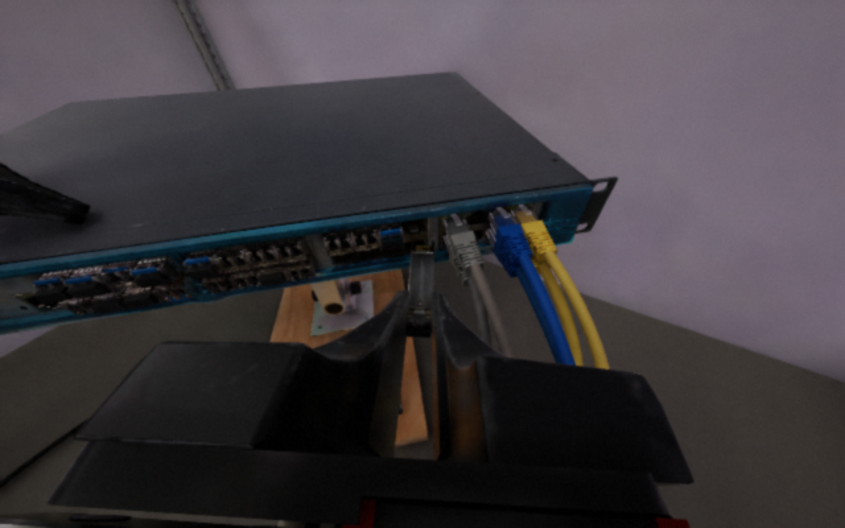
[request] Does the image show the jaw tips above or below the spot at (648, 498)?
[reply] above
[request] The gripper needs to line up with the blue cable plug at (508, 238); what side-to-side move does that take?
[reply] 1.8 inches to the right
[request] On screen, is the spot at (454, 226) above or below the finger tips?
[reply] above
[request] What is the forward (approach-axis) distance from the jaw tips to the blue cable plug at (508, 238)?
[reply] 1.1 inches
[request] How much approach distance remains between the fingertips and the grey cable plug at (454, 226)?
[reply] 1.5 inches
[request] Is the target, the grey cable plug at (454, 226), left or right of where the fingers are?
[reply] right
